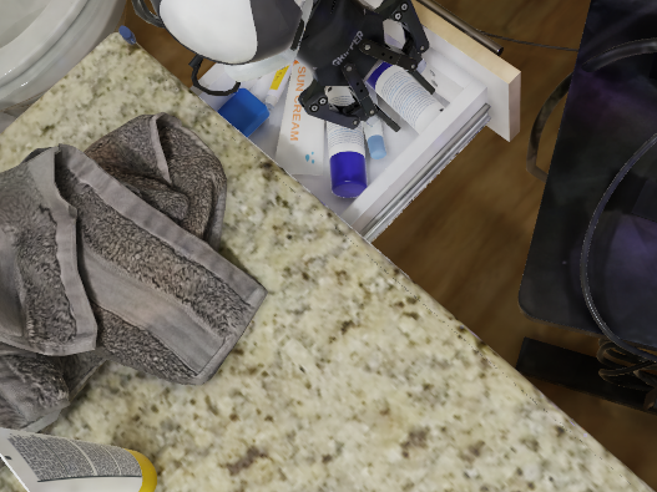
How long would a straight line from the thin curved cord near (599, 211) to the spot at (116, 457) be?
45.0 cm.
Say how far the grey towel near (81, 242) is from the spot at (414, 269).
95.6 cm.
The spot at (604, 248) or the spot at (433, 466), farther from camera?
The spot at (604, 248).
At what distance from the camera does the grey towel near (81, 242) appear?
58.7 cm.
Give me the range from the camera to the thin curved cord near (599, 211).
65.9 cm.
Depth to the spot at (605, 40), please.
75.5 cm.
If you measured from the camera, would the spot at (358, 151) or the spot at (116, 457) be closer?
The spot at (116, 457).
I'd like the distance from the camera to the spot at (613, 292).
66.4 cm.
